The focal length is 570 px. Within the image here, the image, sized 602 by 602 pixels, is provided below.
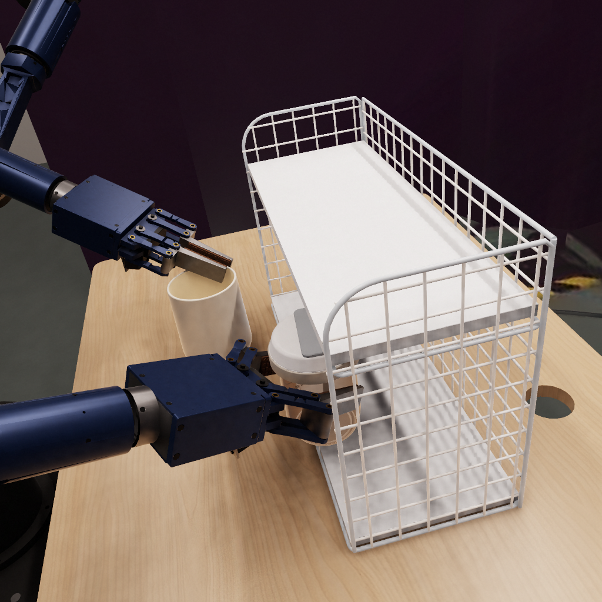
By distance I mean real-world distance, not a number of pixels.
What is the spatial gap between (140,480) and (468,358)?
374mm

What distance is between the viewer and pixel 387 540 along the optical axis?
467mm

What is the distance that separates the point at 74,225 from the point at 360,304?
375 millimetres

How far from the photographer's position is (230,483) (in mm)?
542

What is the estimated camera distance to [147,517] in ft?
1.712

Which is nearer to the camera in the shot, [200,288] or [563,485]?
[563,485]

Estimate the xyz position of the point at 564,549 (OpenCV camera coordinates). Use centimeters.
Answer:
(20.6, 19.4, 44.5)

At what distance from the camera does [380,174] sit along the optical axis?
0.596 metres

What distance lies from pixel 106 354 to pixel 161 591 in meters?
0.357

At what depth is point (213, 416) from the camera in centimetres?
40.1

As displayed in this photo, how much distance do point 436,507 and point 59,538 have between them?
13.30 inches

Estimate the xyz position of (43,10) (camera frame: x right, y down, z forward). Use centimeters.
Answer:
(-33.7, -38.0, 74.4)

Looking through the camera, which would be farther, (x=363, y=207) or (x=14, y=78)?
(x=14, y=78)

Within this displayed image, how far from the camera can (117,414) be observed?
1.236 ft

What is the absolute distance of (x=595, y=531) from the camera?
45.4 cm

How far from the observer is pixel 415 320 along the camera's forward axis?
352 millimetres

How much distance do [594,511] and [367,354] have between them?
263mm

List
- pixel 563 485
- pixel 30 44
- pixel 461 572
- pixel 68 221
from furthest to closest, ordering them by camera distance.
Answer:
pixel 30 44 > pixel 68 221 > pixel 563 485 > pixel 461 572

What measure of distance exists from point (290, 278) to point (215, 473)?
1.174ft

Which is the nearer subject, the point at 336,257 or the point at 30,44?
the point at 336,257

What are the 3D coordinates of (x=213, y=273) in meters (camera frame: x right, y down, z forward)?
(-0.099, -0.032, 0.645)

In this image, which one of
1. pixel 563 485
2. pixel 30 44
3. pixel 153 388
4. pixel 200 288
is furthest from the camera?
pixel 30 44

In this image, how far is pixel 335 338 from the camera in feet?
1.138
